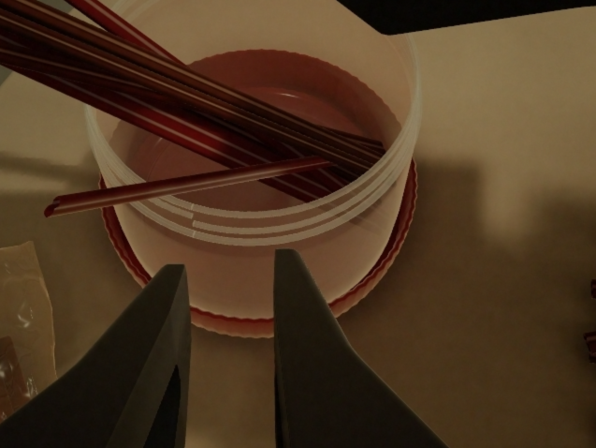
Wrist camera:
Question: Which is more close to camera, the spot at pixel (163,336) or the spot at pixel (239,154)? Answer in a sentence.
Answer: The spot at pixel (163,336) is closer.

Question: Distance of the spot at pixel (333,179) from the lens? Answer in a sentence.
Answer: It's roughly 244 mm from the lens.

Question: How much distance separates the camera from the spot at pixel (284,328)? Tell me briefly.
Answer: About 94 mm.

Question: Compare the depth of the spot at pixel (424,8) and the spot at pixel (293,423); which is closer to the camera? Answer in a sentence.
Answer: The spot at pixel (293,423) is closest.

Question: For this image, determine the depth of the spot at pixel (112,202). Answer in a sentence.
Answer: It's 174 mm away.

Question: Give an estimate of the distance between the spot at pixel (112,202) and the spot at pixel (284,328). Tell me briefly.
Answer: Straight line: 89 mm.

